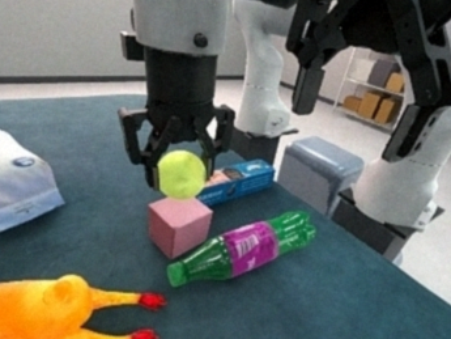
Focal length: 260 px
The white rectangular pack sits 39 centimetres from the camera.
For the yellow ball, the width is 6 centimetres.
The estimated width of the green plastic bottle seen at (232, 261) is 6 centimetres.
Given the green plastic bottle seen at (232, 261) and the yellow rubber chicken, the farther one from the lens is the green plastic bottle.
